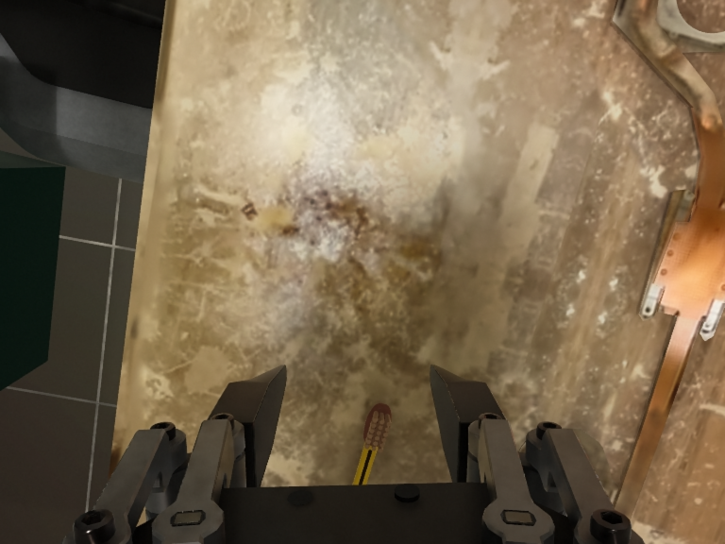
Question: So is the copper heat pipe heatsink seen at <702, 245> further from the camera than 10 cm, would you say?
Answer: Yes

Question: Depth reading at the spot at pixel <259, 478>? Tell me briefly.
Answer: Depth: 14.9 cm.

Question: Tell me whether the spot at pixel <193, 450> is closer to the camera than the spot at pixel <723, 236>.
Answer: Yes

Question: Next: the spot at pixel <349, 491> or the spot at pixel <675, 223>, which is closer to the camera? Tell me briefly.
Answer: That's the spot at pixel <349, 491>.

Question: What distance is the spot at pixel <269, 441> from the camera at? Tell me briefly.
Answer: The camera is 16.5 cm from the spot at pixel <269, 441>.

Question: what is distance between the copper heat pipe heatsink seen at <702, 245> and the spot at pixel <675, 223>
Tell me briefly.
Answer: approx 1.5 cm

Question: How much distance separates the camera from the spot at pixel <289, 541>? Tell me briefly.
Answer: It's about 9.5 cm away.

